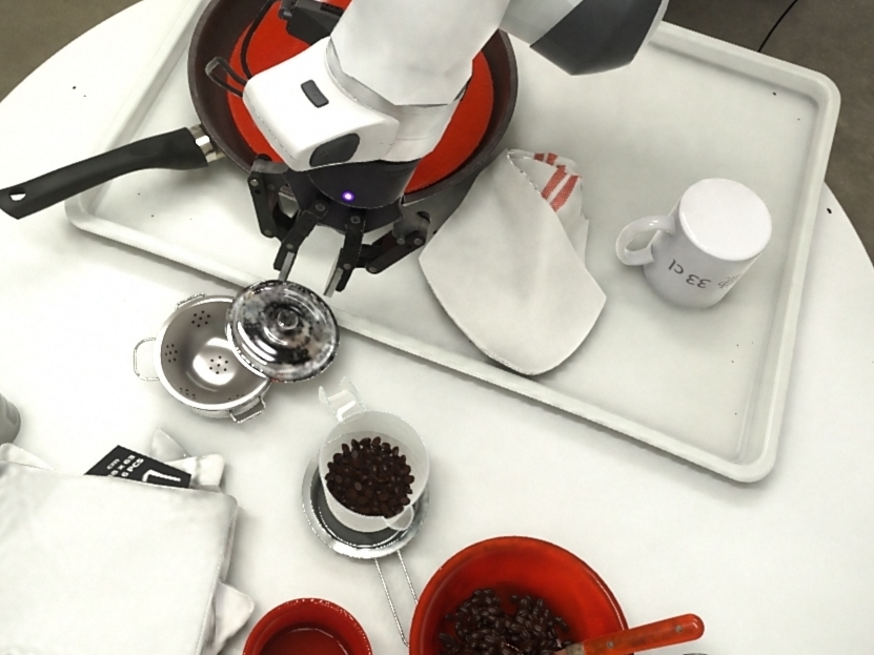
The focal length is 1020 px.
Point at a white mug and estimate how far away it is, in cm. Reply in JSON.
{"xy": [705, 233], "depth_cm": 85.0}
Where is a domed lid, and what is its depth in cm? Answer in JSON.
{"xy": [279, 311], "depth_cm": 84.0}
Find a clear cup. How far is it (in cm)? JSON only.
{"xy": [352, 421], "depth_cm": 78.1}
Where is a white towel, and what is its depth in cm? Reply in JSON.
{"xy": [509, 309], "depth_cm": 88.7}
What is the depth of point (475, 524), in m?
0.83
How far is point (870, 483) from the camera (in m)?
0.87
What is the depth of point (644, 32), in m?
0.60
